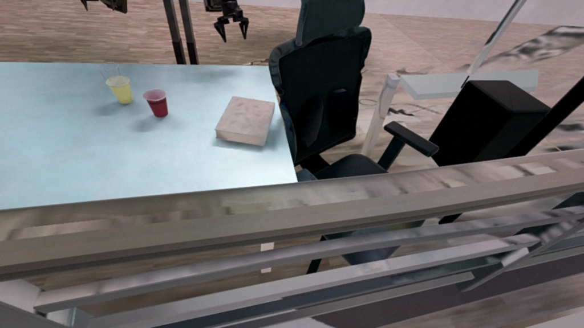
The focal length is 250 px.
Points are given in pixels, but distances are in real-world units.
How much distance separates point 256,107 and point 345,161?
56.3cm

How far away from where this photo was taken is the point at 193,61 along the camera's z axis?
73.05 inches

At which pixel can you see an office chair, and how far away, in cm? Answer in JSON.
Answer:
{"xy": [328, 117], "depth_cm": 114.1}

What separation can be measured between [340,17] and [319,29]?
0.105m

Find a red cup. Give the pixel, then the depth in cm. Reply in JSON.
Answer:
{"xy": [158, 94], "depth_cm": 89.7}

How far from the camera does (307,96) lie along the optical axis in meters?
1.019

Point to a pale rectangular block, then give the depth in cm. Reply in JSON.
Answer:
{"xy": [247, 126], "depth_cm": 86.2}

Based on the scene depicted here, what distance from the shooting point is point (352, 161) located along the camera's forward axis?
1.278 meters

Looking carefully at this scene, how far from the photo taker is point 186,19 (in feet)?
5.423

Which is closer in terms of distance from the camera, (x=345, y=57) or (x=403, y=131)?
(x=345, y=57)

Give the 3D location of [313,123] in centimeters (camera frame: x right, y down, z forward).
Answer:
(9.3, -17.3, 105.7)

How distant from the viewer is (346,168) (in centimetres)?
123.7

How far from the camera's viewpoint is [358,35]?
3.387ft

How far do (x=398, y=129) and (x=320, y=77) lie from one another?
0.445 meters

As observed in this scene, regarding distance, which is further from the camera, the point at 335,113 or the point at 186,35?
the point at 186,35

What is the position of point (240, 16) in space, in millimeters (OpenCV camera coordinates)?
(-217, -622, 1046)

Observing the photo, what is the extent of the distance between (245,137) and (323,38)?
512mm

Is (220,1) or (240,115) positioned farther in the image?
(220,1)

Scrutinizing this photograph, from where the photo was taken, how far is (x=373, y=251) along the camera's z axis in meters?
0.956

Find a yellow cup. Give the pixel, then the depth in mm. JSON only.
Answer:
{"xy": [114, 83], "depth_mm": 922}

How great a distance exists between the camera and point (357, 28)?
3.314ft
